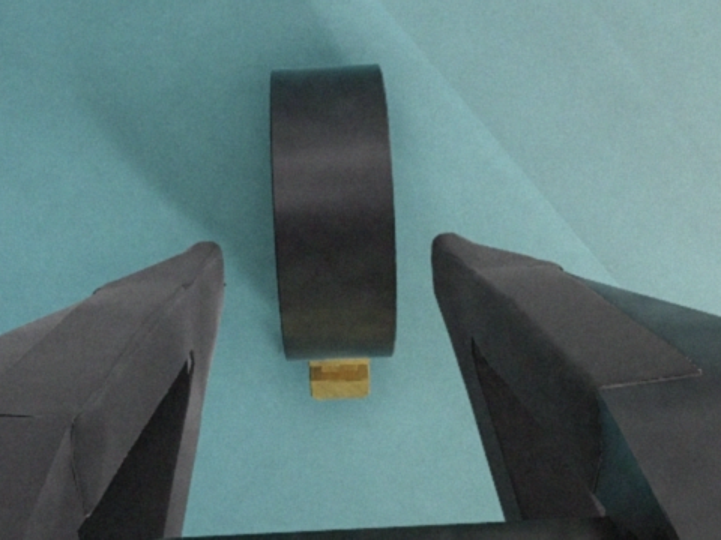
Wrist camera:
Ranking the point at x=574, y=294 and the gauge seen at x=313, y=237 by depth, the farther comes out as the gauge seen at x=313, y=237.
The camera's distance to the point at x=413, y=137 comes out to 8.0 inches.
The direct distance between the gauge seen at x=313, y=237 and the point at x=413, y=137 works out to 2.1 inches.
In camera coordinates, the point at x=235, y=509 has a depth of 9.5 inches.
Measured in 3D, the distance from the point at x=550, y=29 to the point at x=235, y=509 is 4.9 inches.
